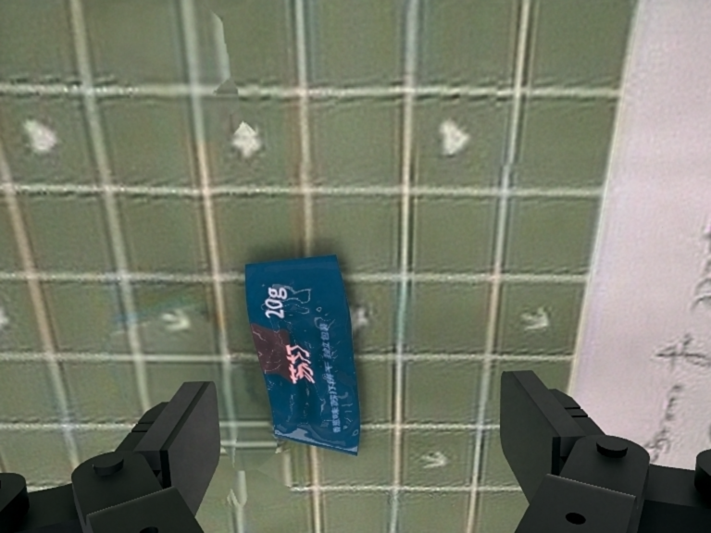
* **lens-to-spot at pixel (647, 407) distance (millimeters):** 350
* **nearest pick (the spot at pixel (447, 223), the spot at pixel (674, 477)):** spot at pixel (674, 477)
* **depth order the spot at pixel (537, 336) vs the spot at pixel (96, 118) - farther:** spot at pixel (537, 336)
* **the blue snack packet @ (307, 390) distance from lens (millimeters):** 331
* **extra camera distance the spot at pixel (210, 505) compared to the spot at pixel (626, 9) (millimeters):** 120
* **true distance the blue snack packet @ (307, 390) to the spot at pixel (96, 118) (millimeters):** 179
